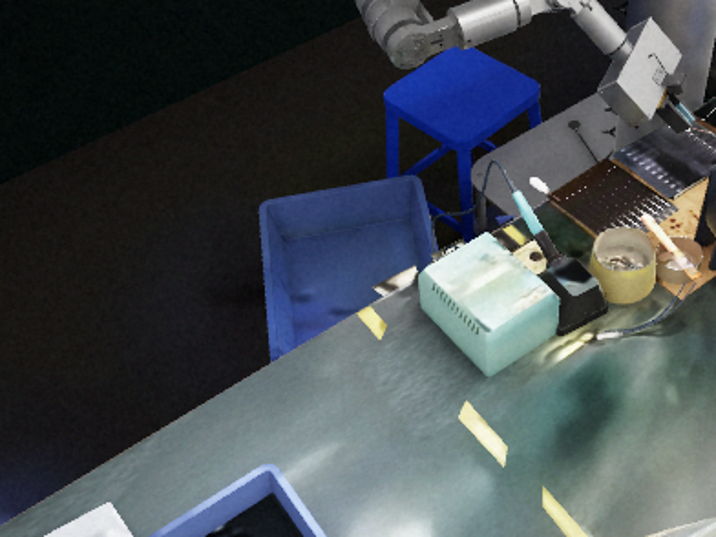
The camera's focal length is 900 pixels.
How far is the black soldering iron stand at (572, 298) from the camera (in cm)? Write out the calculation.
True span ≈ 10.2 cm
Opposite edges: (553, 260), (585, 324)
Span in pixels = √((585 - 553)² + (324 - 260)²) = 72 px
Distance = focal length · true span / span in pixels = 900 · 10.2 / 72 = 127.5 cm
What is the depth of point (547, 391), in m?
1.210
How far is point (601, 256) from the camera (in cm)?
131.8
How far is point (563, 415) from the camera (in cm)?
118.5
